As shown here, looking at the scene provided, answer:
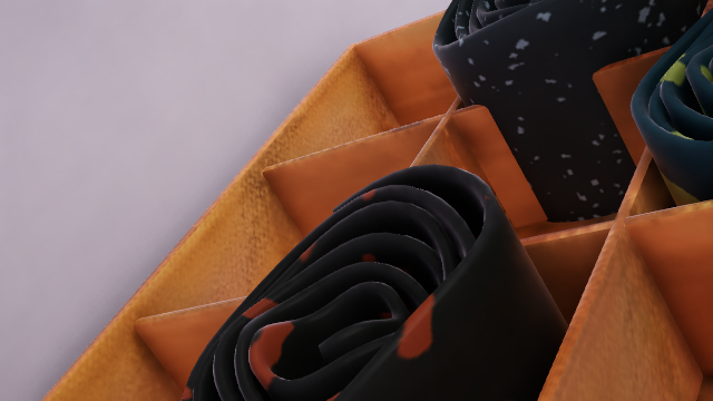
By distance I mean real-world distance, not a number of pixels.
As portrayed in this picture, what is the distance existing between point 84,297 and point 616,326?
18.9 centimetres

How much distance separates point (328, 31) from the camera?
0.490 meters

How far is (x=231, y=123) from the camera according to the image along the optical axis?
432 millimetres

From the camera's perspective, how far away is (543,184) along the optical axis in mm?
357

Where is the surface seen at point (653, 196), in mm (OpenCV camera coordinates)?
(69, -1, 263)

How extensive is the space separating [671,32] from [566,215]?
66 mm

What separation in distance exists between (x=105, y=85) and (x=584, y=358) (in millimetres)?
221

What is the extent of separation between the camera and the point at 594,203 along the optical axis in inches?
13.82

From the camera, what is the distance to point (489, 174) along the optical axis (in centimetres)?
36.6

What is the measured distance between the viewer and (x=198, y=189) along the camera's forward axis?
411 mm

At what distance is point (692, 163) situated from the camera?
9.57 inches

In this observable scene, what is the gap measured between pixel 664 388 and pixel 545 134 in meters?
0.114

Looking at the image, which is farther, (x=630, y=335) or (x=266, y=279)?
(x=266, y=279)

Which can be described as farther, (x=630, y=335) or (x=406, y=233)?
(x=406, y=233)

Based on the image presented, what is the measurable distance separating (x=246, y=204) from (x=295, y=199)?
0.063 ft

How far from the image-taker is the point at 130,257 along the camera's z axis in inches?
14.98

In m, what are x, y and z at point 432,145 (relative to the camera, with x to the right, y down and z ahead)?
(0.023, -0.017, 0.347)

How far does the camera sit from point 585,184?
34.8cm

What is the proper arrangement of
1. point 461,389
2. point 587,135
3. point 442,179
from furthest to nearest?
1. point 587,135
2. point 442,179
3. point 461,389

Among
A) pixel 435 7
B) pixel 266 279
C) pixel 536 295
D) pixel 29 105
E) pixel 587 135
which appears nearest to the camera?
pixel 536 295

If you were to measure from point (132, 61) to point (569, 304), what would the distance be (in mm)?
197

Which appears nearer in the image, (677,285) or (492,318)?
(492,318)

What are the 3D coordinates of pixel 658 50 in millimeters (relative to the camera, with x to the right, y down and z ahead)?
(84, -42, 317)
